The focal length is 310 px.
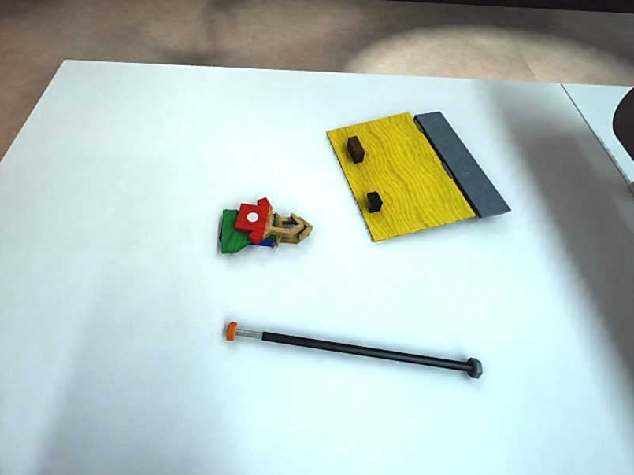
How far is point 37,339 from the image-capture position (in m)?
0.22

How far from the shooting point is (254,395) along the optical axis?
22.8 centimetres

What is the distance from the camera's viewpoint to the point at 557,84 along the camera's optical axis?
0.48m

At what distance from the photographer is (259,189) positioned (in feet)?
1.06

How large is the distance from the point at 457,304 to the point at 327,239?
0.13 metres

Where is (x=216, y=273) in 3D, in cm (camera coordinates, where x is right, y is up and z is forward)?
(-9.3, -3.3, 27.0)

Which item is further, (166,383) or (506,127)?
(506,127)

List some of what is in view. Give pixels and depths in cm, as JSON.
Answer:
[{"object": "green toy", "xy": [228, 244], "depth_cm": 27.0}, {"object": "yellow door", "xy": [413, 192], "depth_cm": 33.3}, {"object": "red toy", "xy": [258, 230], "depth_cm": 27.3}]

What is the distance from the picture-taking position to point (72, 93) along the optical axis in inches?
14.10

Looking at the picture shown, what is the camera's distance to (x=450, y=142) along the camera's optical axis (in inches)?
14.46

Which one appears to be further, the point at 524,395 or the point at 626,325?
the point at 626,325

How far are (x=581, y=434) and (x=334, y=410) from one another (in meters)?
0.18

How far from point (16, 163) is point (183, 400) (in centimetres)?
31.2

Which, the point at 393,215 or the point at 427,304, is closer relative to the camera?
the point at 427,304

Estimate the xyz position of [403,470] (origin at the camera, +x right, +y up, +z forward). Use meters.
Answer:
(0.058, -0.162, 0.220)

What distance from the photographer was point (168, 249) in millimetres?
274

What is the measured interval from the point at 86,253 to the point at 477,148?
1.449 ft

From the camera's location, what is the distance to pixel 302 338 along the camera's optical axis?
0.24m
